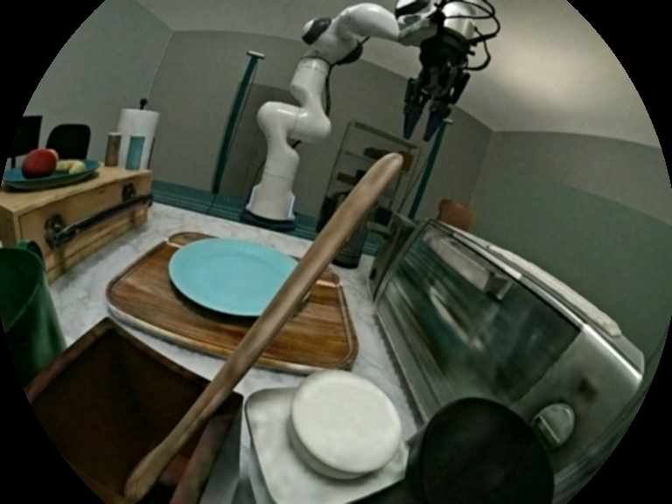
Seen from the camera, the wooden spoon near (335, 238) lies at a depth of 3.2in.
Seen from the camera, the brown pepper shaker near (108, 160) lies at a depth of 14.2in.
Seen from the camera, the spot at pixel (160, 395) lies at a depth of 3.4in.
Seen from the camera, the spot at pixel (218, 341) lies at a depth of 9.8in.
Seen from the camera, the spot at pixel (453, 333) lies at a depth of 8.8in.
